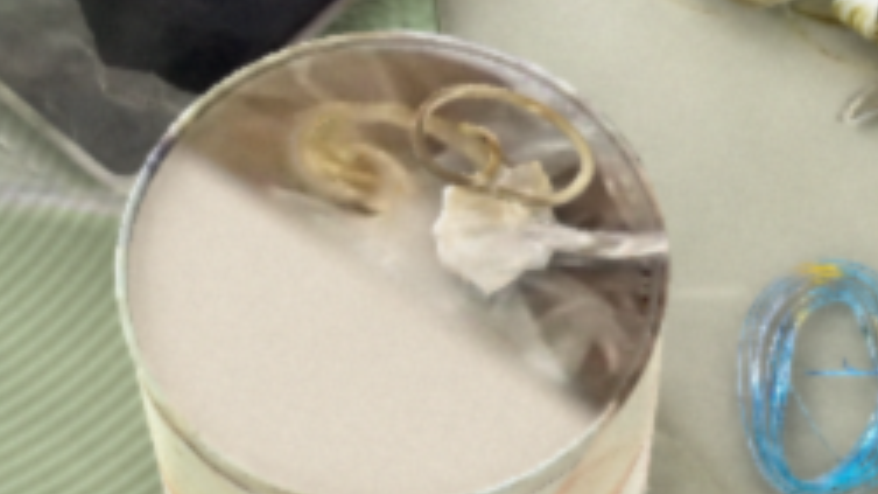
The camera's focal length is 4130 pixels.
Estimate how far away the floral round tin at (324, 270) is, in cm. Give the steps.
True span ≈ 13.5 cm
Opposite edges: (140, 387), (591, 103)
Span in the image = √((591 − 140)² + (387 − 103)²) = 533 px
Depth = focal length × true span ÷ span in the image = 4130 × 13.5 ÷ 533 = 104.6 cm
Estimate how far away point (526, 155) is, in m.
1.021
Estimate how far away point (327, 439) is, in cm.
98.4
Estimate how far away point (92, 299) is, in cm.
112.3
